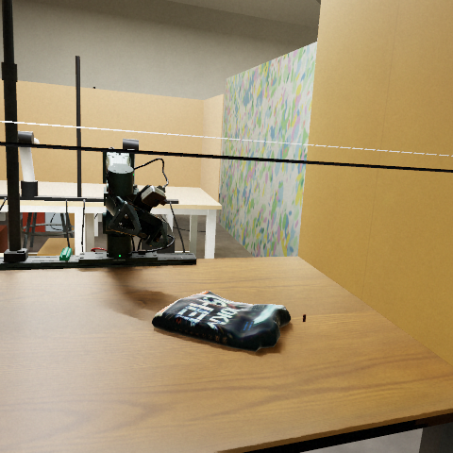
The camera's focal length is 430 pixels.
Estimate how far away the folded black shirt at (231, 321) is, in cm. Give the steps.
True size ~ 23.0 cm
Edge pixels: (164, 308), (280, 331)
Size in the image = sqrt((280 - 164)**2 + (331 - 308)**2) = 118 px
Distance = focal length * true size / size in the image = 430 * 23.0 / 118 = 83.8 cm
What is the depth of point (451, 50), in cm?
77.4
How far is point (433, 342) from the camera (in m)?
0.814
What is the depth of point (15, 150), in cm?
105.3
